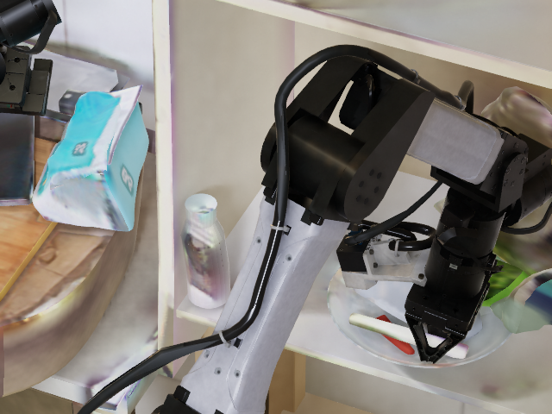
What's the z-distance of the long white strip at [403, 333] from the camera?
=> 2.17 metres
What's the z-distance of the spot at pixel [25, 178] from the camera?
=> 2.29 metres
What's the z-distance of the turquoise tissue pack at [89, 150] from the camera?
=> 2.21 metres
What's the z-distance of the white translucent container at [202, 275] from the camera?
=> 2.20 metres
What's the z-distance of the spot at pixel [91, 208] from the camera?
=> 2.23 metres
What's the z-distance of the spot at pixel [252, 368] from the camera?
=> 1.80 metres
Estimate the depth separation of the spot at pixel [340, 272] relative to the spot at pixel [402, 153].
=> 0.43 metres
